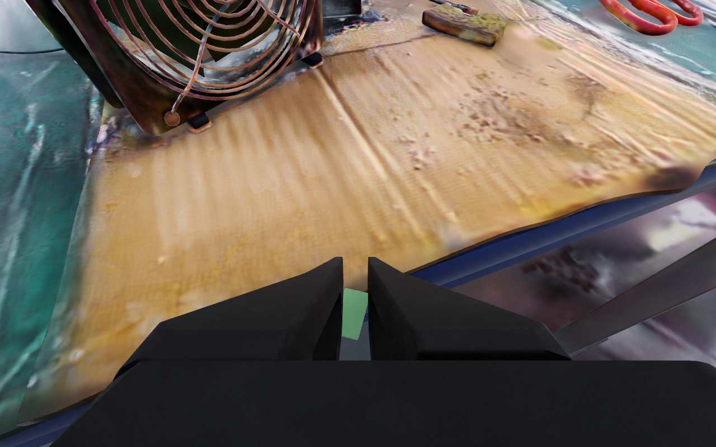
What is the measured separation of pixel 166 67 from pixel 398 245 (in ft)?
0.537

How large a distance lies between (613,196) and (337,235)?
0.429 feet

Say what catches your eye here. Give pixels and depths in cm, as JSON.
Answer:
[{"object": "black fan", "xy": [121, 75], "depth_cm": 14.1}, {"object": "red scissors", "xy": [634, 24], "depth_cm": 25.2}, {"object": "small olive green sponge", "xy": [494, 27], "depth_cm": 23.7}]

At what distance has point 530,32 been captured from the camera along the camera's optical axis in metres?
0.252

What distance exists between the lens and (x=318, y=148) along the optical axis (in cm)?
16.9

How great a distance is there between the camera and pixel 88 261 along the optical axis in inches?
5.06

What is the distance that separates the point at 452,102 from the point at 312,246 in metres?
0.129

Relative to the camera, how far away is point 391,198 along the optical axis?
0.488 ft

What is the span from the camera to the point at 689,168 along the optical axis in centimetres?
16.1

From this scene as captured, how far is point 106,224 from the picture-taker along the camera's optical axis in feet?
0.457

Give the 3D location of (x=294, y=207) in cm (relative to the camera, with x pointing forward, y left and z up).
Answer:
(14.6, 2.9, 0.8)

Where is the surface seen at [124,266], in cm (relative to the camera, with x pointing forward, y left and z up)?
(12.7, 9.3, -1.7)

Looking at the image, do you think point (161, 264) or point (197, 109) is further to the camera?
point (197, 109)

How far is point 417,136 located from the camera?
17.5 cm

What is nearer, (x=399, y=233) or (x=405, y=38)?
(x=399, y=233)

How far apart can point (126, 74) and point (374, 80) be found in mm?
135

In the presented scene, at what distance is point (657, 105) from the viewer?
194 mm

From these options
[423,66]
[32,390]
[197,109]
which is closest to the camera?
[32,390]
